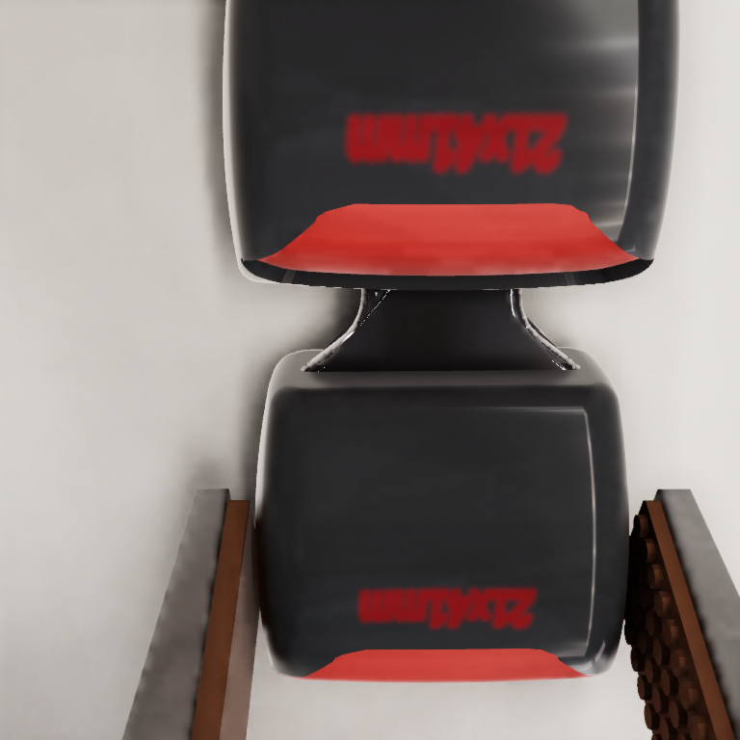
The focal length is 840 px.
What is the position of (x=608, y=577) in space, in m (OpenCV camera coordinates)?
(0.030, 0.026, 0.106)

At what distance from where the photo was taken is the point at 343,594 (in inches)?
4.19

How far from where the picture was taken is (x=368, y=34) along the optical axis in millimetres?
85

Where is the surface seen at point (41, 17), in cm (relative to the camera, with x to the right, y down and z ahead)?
(-4.4, -4.7, 11.3)

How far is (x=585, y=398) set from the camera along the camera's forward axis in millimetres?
105

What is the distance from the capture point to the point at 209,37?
11.3 cm

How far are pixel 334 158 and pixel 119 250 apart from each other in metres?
0.05

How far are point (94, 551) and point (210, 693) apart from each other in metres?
0.05

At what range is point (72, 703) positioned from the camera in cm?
15.0

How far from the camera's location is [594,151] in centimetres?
8.7

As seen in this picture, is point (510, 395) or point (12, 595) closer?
point (510, 395)

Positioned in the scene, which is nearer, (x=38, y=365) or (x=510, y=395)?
(x=510, y=395)

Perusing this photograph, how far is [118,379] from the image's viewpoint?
130 mm

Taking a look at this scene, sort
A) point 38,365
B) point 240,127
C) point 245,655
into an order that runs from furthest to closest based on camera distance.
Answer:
point 38,365
point 245,655
point 240,127

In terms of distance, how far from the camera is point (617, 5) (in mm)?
84

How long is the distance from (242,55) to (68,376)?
0.06m

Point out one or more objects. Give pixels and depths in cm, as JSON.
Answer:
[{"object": "black buckle", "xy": [510, 460], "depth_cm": 10.5}]
